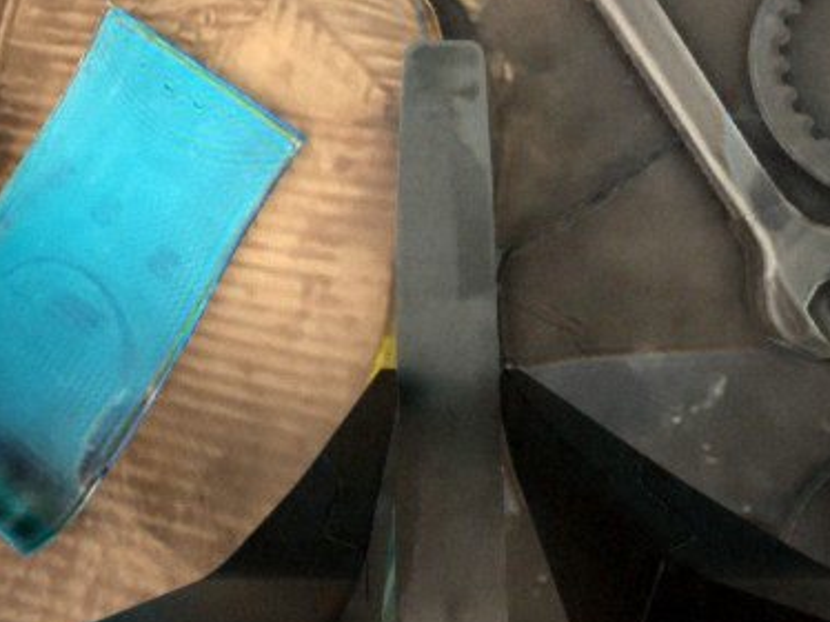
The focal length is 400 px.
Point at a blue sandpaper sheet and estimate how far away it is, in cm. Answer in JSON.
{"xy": [14, 429], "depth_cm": 14.3}
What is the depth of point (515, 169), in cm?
16.6
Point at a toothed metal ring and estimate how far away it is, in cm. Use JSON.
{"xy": [771, 18], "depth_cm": 16.3}
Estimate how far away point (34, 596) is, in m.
0.141
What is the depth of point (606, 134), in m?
0.166
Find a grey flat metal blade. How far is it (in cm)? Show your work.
Position in the image: (451, 109)
Opposite edges: (395, 345), (499, 345)
Span in pixels = 499 - 395 = 104 px
Physical span ~ 2.6 cm
Distance = focal length * physical span / span in pixels = 400 * 2.6 / 104 = 10.0 cm
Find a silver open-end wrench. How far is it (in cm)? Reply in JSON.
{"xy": [631, 9], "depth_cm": 16.2}
